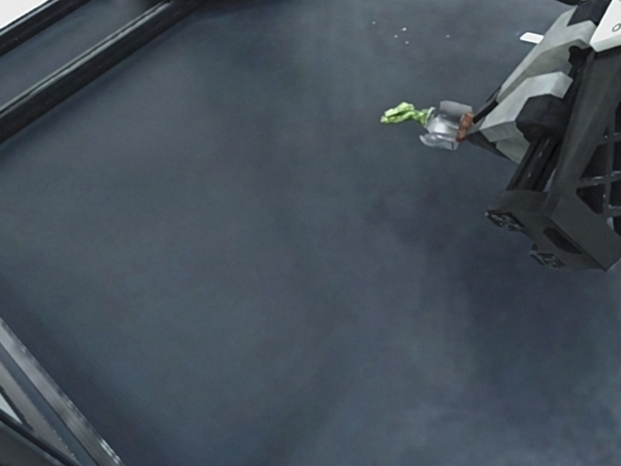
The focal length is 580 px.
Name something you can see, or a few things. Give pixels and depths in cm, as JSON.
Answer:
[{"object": "candy", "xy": [456, 123], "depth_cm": 35.1}]

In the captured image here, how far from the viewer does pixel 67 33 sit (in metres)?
0.67

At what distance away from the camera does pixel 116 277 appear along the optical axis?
39.0cm

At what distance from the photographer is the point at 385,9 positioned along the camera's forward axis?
54.1cm

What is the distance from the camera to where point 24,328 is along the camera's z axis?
1.242ft

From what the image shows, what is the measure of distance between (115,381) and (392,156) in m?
0.23

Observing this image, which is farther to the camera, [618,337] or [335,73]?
[335,73]

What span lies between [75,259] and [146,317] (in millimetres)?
87

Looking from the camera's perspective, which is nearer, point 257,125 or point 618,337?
point 618,337

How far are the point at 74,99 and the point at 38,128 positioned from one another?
0.04m

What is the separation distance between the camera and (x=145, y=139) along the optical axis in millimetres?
492

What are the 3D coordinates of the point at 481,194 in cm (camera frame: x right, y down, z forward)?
(10.7, -2.4, 36.3)

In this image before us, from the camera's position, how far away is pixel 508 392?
0.28m

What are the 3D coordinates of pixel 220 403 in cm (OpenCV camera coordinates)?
(-4.8, 9.0, 30.9)

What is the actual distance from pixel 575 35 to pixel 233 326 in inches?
9.04

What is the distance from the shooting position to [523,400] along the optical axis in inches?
10.71

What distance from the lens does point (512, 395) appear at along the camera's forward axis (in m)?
0.28

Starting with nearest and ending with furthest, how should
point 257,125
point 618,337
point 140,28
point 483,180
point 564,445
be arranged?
point 564,445 < point 618,337 < point 483,180 < point 257,125 < point 140,28
